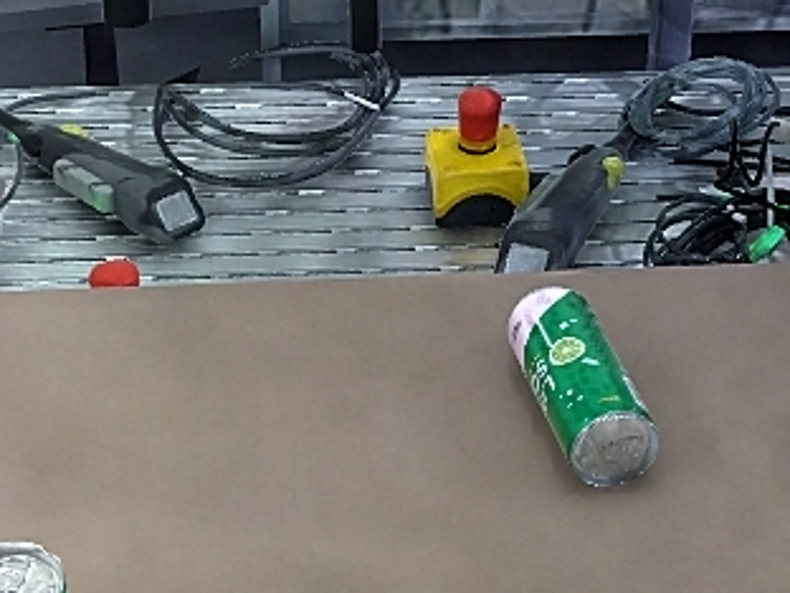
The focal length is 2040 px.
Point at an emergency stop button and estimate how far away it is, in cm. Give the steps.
Pixel: (489, 165)
Opposite edges: (428, 193), (518, 137)
Size in pixels = sqrt((518 - 428)**2 + (193 - 137)**2) = 106 px
Actual size ~ 8.4 cm
Depth = focal length * actual size / size in pixels = 2040 * 8.4 / 106 = 161.7 cm
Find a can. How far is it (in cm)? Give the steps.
Pixel: (578, 401)
Opposite edges: (542, 405), (622, 365)
Size in pixels = sqrt((622 - 542)**2 + (405 - 365)**2) = 89 px
Actual size ~ 5.1 cm
Depth = focal length * actual size / size in pixels = 2040 * 5.1 / 89 = 116.9 cm
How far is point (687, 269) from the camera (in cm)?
133.3
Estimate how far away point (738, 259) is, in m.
1.505
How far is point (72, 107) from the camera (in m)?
1.769
